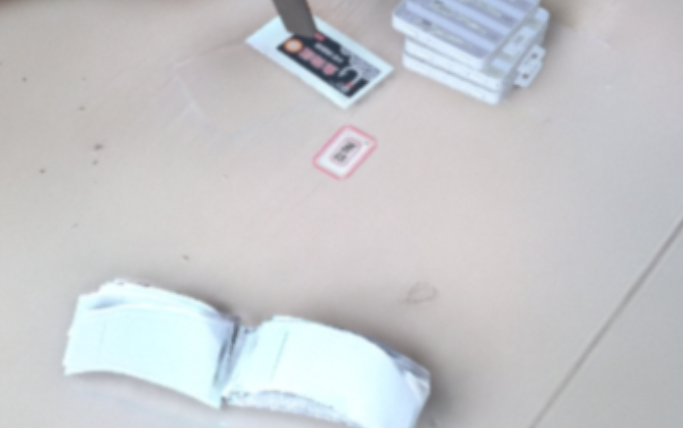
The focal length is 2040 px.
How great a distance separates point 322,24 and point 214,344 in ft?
0.823

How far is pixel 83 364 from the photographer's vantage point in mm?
1089

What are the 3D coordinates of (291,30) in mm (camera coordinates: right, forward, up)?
(-29, 1181, 106)

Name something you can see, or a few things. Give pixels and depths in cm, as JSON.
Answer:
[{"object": "clear hook box", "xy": [489, 10], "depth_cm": 121.8}]

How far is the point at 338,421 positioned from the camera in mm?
1075

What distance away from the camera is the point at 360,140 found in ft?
3.920

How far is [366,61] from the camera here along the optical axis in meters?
1.228

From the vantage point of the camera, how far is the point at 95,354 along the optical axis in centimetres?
109.0

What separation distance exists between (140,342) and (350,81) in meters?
0.226

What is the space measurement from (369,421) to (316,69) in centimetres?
26.6

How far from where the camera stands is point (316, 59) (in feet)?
4.027

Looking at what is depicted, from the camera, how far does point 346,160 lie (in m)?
1.186

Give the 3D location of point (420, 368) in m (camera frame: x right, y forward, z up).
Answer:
(0.041, 1.069, -0.080)

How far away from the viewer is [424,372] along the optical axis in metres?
1.068

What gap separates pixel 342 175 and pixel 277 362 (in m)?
0.159
